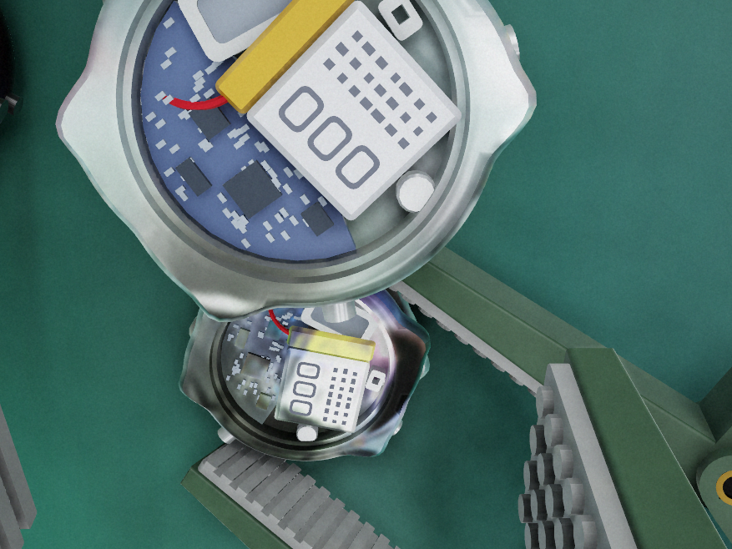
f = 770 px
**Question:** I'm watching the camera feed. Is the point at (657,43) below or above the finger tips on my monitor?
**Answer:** Above.

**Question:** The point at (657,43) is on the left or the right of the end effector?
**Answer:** Right.

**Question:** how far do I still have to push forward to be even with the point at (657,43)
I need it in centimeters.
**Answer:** Roughly 9.3 centimeters.

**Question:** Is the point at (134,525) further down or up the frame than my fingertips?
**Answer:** Down.

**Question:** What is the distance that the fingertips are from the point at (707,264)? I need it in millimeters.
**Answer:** Roughly 122 millimeters.

